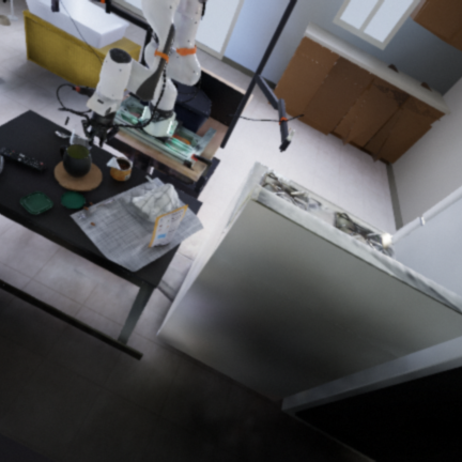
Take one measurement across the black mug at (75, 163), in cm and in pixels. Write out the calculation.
Actual size ≈ 13.0 cm
Opposite edges: (75, 144), (75, 177)
Size in pixels = 177 - 144 = 33 px
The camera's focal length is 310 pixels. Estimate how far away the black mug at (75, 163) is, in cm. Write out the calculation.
Distance = focal length · actual size / size in pixels = 310 · 13.0 / 33 = 122.1 cm
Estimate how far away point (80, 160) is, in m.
1.164
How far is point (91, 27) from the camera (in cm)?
251.5
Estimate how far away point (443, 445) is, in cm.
126.6
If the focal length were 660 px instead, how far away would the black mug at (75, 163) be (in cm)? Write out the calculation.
Distance = focal length · actual size / size in pixels = 660 · 13.0 / 33 = 260.0 cm
